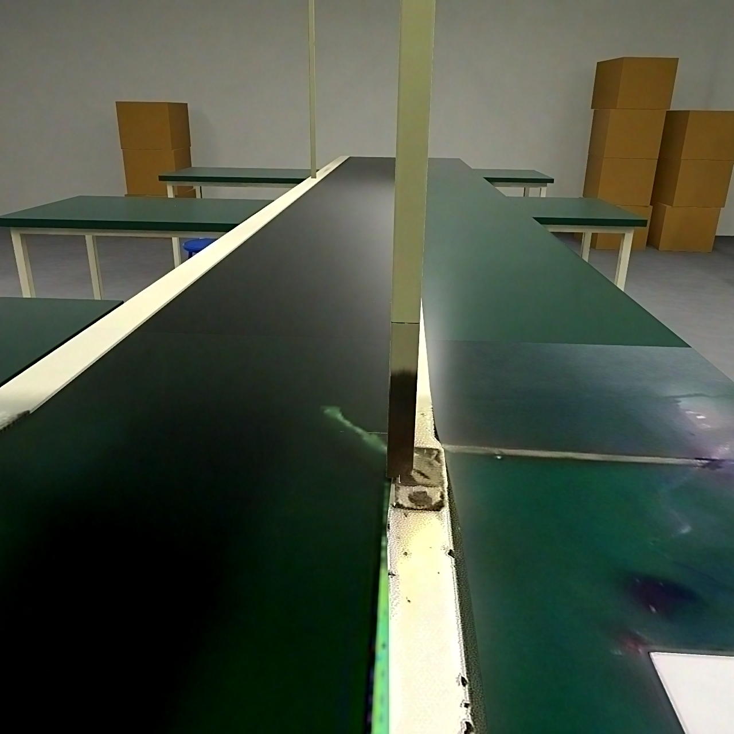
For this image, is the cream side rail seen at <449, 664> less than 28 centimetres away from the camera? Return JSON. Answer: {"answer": false}
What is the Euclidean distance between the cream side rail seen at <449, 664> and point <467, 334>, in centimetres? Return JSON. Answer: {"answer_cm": 68.5}
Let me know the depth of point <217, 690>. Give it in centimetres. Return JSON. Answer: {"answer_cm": 40.0}
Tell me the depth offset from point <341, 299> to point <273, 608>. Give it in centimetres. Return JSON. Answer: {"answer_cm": -77.0}
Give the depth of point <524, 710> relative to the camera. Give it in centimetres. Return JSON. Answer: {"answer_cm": 38.6}
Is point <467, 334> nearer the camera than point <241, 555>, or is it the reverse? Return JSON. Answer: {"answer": "point <241, 555>"}
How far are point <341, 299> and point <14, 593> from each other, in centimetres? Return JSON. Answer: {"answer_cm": 84.3}
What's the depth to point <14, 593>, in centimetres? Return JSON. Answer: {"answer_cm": 47.7}
